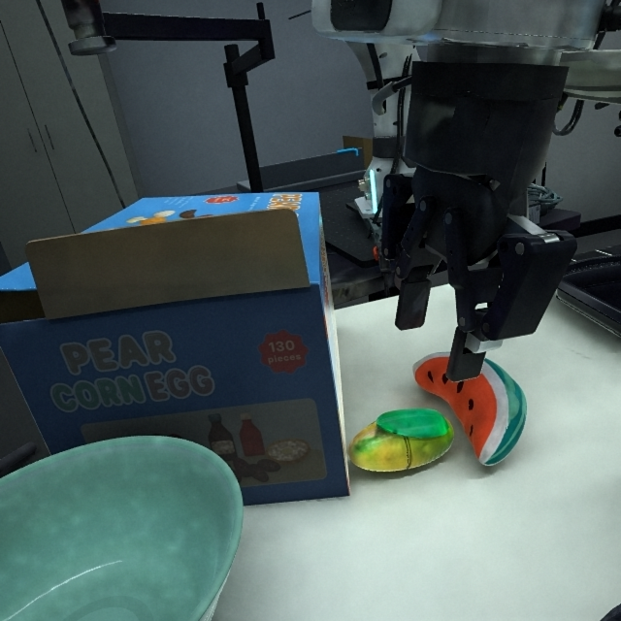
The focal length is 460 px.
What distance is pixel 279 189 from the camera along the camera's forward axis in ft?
4.57

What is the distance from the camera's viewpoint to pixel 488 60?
20.5 cm

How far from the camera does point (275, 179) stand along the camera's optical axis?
4.613 feet

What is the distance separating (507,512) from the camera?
0.30 meters

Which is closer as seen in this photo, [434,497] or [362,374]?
[434,497]

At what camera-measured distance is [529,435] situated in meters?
0.35

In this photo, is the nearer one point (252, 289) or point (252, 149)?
point (252, 289)

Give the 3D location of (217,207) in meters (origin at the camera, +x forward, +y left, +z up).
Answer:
(0.449, 0.089, 0.100)

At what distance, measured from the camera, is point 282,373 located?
0.28 metres

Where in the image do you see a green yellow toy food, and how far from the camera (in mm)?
(392, 435), 323 mm

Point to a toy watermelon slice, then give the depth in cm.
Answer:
(497, 423), 31.6 cm

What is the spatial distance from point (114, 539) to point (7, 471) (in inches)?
66.56

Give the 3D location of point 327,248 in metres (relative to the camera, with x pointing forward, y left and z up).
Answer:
(0.853, -0.031, 0.113)

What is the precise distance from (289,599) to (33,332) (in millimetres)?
213

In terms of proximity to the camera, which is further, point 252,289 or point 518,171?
point 252,289

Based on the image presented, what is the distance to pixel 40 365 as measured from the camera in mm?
282

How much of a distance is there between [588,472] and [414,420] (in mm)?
120

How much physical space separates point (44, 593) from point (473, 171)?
32.7 cm

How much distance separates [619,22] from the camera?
202 millimetres
